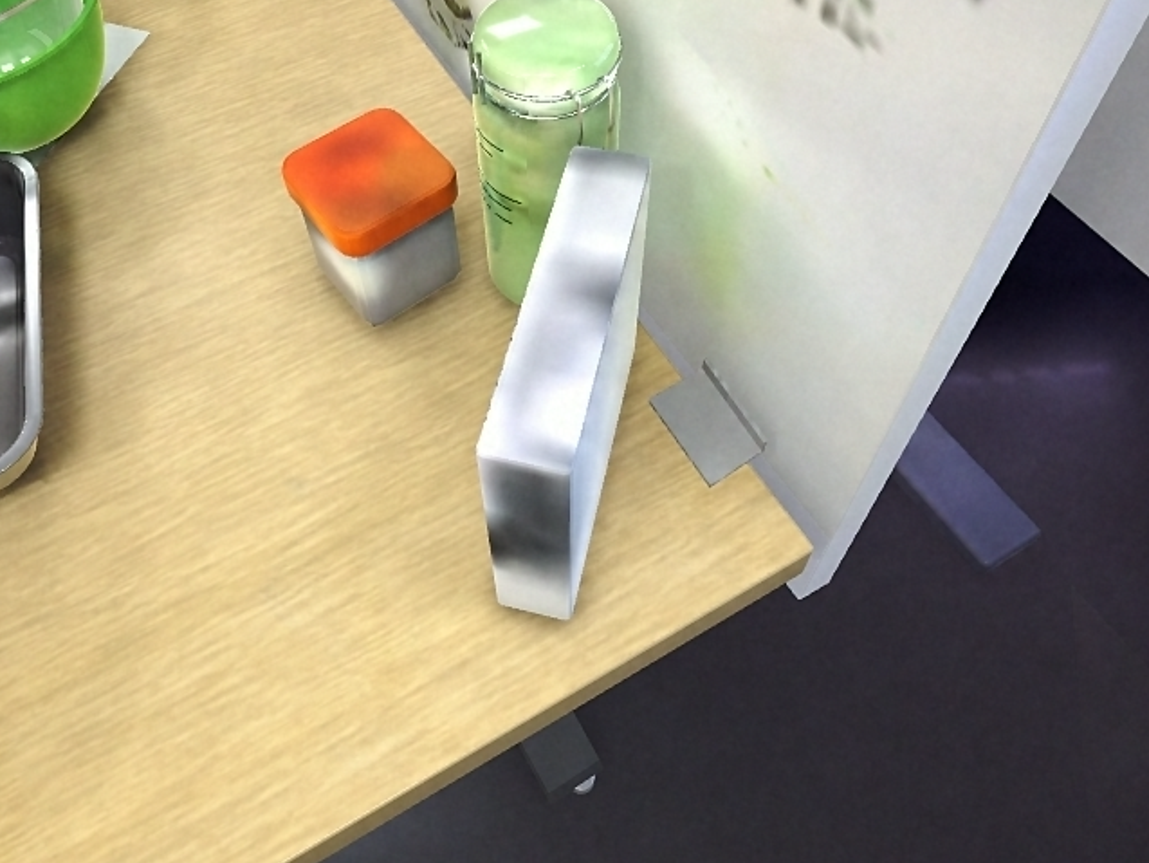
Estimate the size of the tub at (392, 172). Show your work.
Actual size ≈ 10.2 cm
Edge pixels: (339, 128), (428, 295)
Apparent size = sqrt((428 - 339)^2 + (295 - 128)^2) = 189 px
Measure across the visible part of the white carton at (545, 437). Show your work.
Actual size ≈ 20.3 cm
Edge pixels: (506, 606), (613, 151)
Apparent size = sqrt((613 - 506)^2 + (606 - 151)^2) = 467 px
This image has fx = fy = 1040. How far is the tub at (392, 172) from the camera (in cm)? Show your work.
Distance = focal length * actual size / apparent size = 1040 * 10.2 / 189 = 56.1 cm
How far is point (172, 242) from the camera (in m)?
0.619
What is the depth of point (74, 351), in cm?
57.6
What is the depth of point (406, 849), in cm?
109.7
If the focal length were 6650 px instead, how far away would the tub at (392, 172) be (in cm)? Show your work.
Distance = focal length * actual size / apparent size = 6650 * 10.2 / 189 = 358.9 cm
